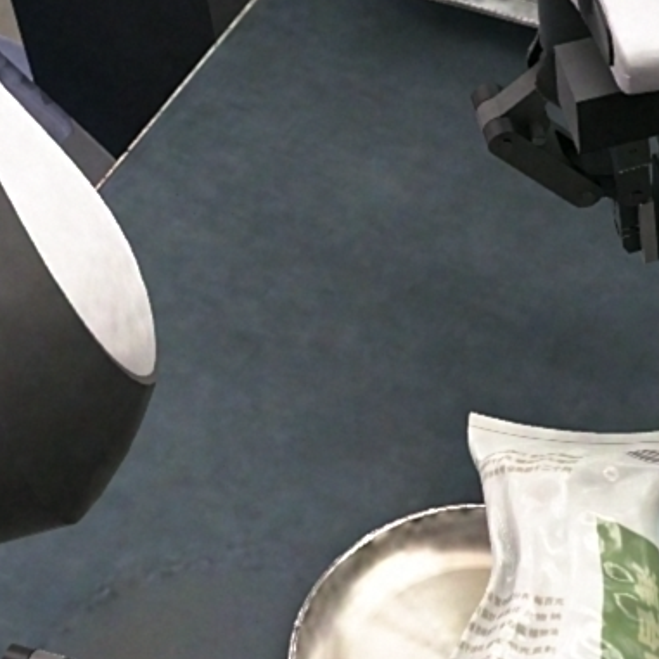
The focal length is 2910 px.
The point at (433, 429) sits 1150 millimetres from the camera.
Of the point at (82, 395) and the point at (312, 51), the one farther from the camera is the point at (312, 51).
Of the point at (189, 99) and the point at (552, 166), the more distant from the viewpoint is the point at (189, 99).
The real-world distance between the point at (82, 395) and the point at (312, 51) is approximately 678 millimetres.
